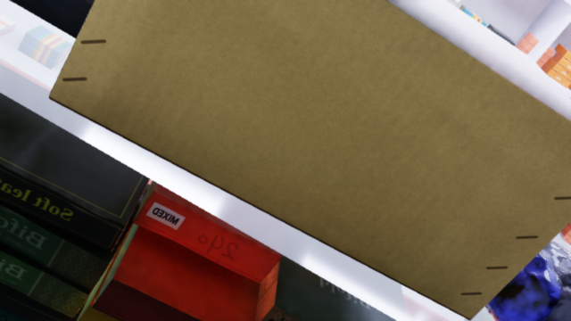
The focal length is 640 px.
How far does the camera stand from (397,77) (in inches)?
14.21

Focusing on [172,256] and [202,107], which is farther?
[172,256]

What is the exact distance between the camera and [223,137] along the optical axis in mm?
380

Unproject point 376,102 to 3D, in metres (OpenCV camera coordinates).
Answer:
(0.052, -0.034, 0.368)

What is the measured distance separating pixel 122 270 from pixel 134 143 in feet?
0.313

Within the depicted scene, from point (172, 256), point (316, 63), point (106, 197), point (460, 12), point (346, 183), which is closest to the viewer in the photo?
point (316, 63)

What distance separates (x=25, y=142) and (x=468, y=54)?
28.8 centimetres

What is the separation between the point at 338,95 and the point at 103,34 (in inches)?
5.29

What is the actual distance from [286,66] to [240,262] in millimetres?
168

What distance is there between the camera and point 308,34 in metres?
0.350

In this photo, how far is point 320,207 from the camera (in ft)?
1.321

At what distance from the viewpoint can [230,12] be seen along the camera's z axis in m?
0.344

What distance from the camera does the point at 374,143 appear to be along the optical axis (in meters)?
0.381

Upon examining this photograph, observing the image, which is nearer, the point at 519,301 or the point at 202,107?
the point at 202,107

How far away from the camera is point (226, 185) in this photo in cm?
39.6

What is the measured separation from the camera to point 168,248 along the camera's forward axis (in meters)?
0.469

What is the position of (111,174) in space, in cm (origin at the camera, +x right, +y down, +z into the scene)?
(-12.3, 1.0, 45.4)
